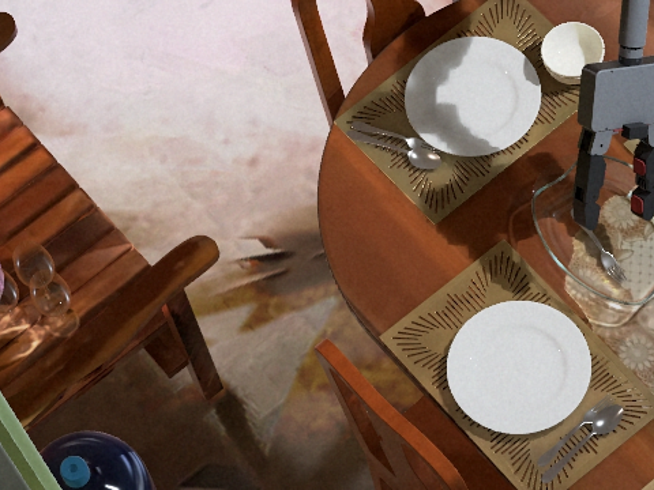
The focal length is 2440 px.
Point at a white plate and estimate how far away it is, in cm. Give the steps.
Position in the image: (480, 90)
Edge pixels: (405, 96), (540, 96)
Size in pixels = 540 - 405 = 135 px
Real size ≈ 26.0 cm
Distance = focal length × real size / size in pixels = 2440 × 26.0 / 135 = 469.9 cm
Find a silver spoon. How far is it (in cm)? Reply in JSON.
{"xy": [425, 162], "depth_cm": 462.6}
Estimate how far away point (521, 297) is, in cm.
448.9
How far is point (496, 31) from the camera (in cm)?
473.7
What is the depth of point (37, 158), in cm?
518.6
